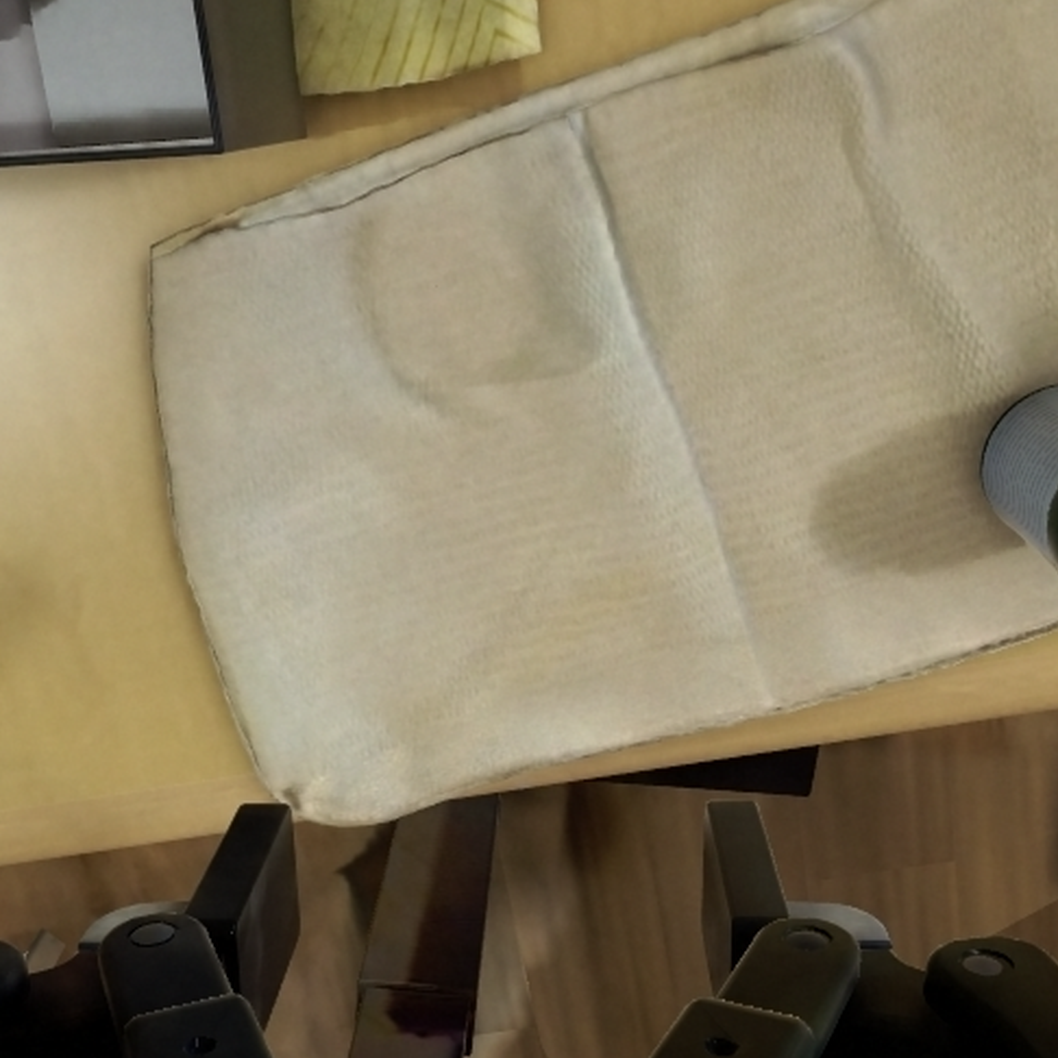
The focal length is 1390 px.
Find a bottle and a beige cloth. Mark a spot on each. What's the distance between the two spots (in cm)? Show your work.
Bottle: pixel (1032, 477), depth ≈ 41.2 cm
Beige cloth: pixel (911, 181), depth ≈ 42.8 cm
Offset across the image ≈ 9.9 cm
Depth offset = 42.8 − 41.2 = 1.6 cm
Distance = √(offset across the image² + depth offset²) = √(9.9² + 1.6²) = 10.0 cm
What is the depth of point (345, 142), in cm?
43.1
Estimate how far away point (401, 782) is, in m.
0.50
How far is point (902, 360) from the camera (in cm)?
44.9
